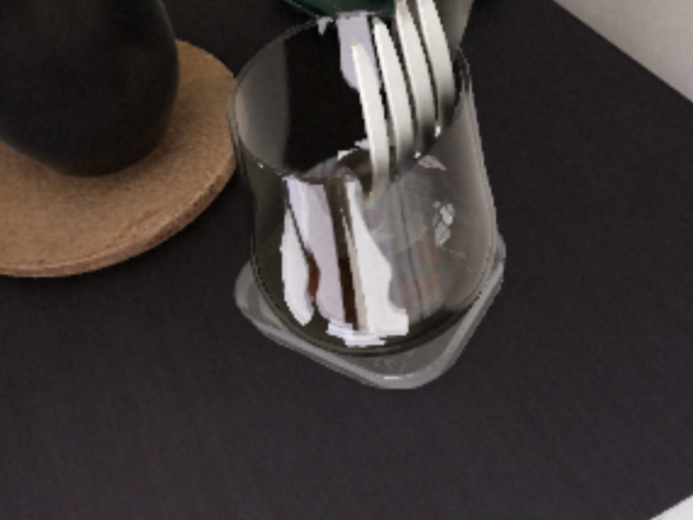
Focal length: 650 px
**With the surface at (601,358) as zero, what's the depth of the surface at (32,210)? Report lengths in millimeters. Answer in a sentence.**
The surface at (32,210) sits 67 mm further back.

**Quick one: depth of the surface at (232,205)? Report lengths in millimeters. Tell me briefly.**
334 mm.

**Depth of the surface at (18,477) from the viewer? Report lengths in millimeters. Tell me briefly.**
Around 255 mm.

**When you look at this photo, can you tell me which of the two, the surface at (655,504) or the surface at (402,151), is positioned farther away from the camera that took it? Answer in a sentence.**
It would be the surface at (655,504).

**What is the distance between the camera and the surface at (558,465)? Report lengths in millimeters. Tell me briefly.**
Estimated at 240 mm.

